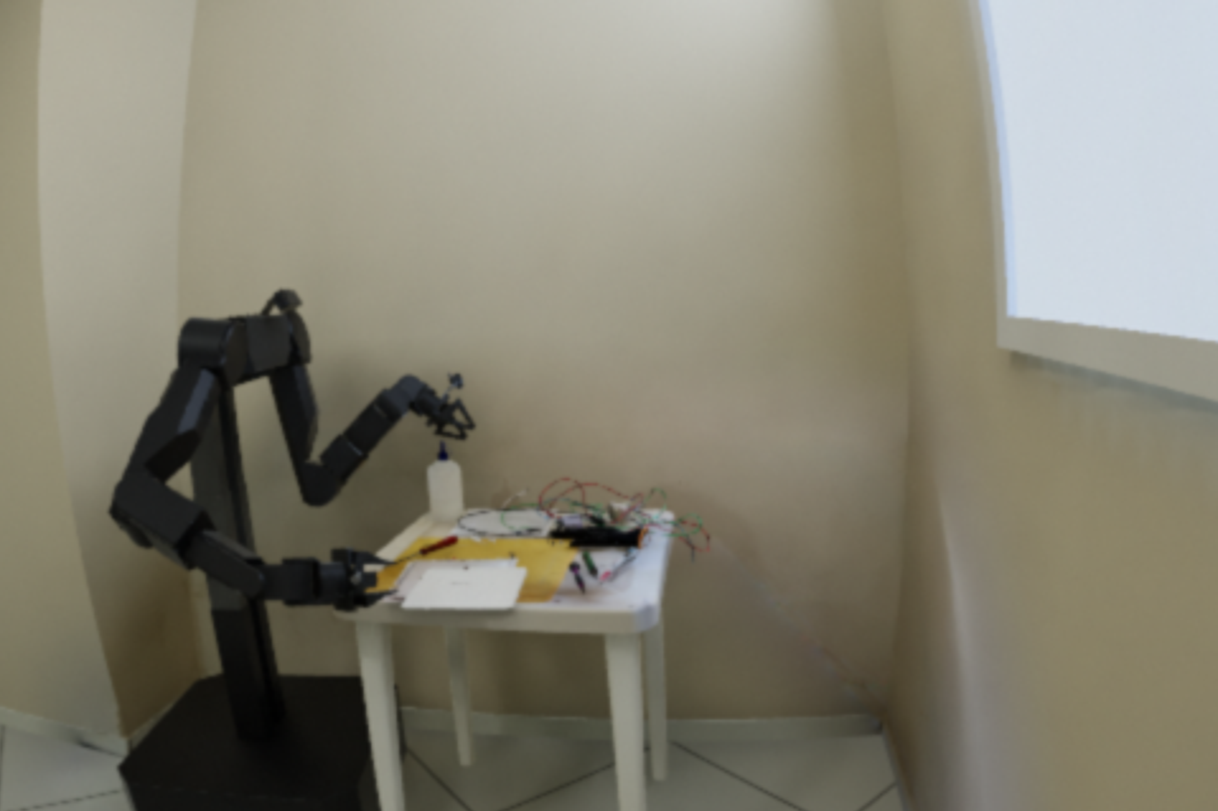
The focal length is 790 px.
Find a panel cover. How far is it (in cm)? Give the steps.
Location: (486, 591)
Edges: (414, 589), (520, 586)
Apparent size = √((520 - 414)² + (589 - 586)²) = 106 px
Actual size ≈ 18.9 cm
Distance = focal length × actual size / apparent size = 790 × 18.9 / 106 = 140.9 cm
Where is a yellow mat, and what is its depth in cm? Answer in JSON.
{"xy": [540, 575], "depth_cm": 141.9}
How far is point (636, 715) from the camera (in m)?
1.295
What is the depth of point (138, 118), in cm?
195.5
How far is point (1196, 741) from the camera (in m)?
0.493
